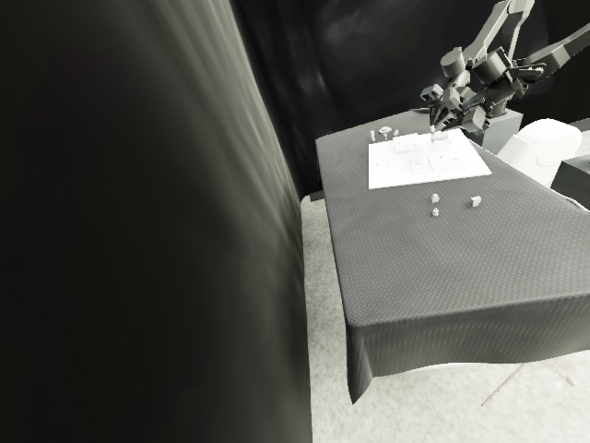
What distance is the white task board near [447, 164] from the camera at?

84.6 centimeters

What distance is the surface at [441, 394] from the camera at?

99.0 centimeters

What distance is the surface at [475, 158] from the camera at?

83.9 centimeters

